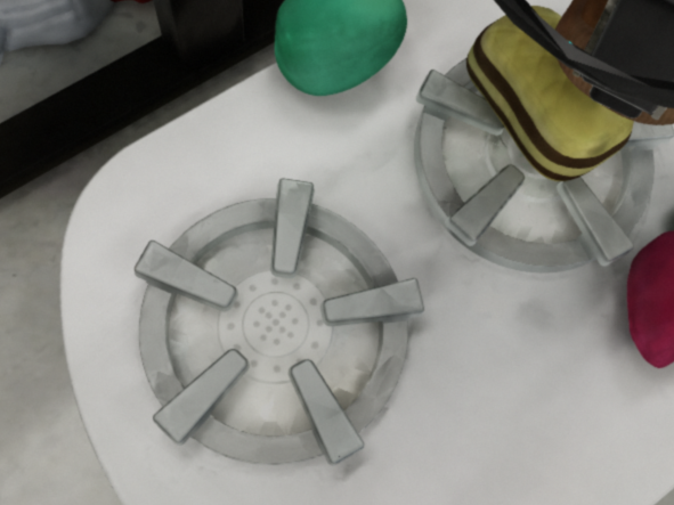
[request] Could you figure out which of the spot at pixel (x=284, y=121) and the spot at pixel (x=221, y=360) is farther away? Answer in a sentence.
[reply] It's the spot at pixel (x=284, y=121).
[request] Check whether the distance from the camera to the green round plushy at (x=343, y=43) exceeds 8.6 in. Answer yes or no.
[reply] yes
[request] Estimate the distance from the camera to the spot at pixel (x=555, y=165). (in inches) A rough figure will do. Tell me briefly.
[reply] Around 15 in.
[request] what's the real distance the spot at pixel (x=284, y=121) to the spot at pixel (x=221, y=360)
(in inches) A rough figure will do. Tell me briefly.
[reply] Roughly 5 in.
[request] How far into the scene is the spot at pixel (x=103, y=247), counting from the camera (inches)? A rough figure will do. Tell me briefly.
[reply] Close to 15 in.
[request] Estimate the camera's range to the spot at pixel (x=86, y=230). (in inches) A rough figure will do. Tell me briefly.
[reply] 15 in from the camera.
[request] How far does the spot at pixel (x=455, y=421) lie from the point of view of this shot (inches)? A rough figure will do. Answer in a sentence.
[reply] Its depth is about 15 in.
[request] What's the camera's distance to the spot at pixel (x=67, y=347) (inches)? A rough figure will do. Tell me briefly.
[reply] Estimated at 15 in.
